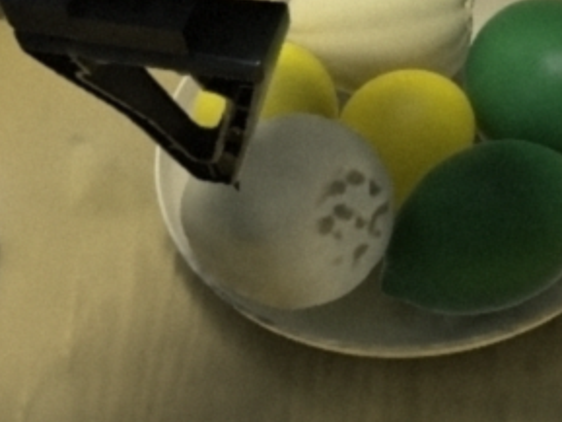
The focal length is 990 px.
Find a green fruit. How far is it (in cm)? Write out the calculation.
Location: (498, 247)
Edge pixels: (467, 314), (510, 140)
Size in the image = √((510 - 467)² + (314 - 140)²) = 179 px
Actual size ≈ 6.1 cm
Depth = focal length × actual size / size in the image = 990 × 6.1 / 179 = 33.7 cm
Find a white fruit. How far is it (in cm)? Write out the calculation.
Location: (294, 232)
Edge pixels: (213, 276), (375, 151)
Size in the image = √((375 - 213)² + (276 - 151)²) = 205 px
Actual size ≈ 6.9 cm
Depth = focal length × actual size / size in the image = 990 × 6.9 / 205 = 33.3 cm
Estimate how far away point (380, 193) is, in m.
0.338
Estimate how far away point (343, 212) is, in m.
0.328
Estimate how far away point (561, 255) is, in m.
0.329
